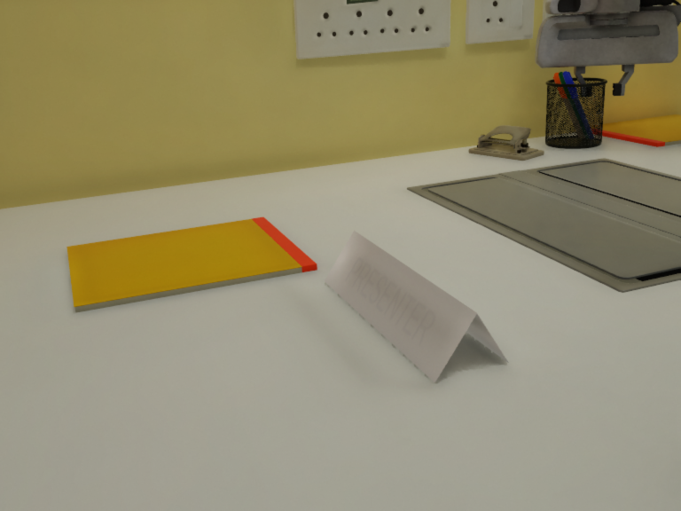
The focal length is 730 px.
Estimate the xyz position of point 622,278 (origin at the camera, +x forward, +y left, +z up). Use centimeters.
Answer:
(60.8, -23.4, -1.9)

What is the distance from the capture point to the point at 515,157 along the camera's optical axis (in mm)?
1063

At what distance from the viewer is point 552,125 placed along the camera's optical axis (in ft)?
3.680

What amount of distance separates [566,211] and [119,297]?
1.557 ft

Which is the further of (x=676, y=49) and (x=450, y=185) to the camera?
(x=676, y=49)

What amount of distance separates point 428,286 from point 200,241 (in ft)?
1.047

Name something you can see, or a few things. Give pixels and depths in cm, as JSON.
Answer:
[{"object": "grey rectangular panel", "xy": [648, 189], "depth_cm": 86.2}, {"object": "black mesh pen holder", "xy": [591, 143], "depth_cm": 113.5}, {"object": "yellow notepad", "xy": [206, 255], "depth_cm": 71.0}, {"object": "white tent name card", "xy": [357, 272], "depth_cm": 60.1}, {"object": "hole punch", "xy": [520, 153], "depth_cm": 106.7}]

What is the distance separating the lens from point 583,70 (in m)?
1.100

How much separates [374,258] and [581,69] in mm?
673

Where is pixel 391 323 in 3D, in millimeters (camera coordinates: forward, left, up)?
(529, -37, -49)

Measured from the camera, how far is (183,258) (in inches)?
27.80

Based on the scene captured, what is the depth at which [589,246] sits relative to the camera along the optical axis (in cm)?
68.5

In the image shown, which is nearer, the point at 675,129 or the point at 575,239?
the point at 575,239

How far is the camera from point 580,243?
693 millimetres

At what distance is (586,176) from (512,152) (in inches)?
6.30

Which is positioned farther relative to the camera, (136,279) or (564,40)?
(564,40)

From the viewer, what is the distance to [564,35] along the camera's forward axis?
42.69 inches

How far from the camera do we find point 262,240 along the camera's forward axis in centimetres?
74.5
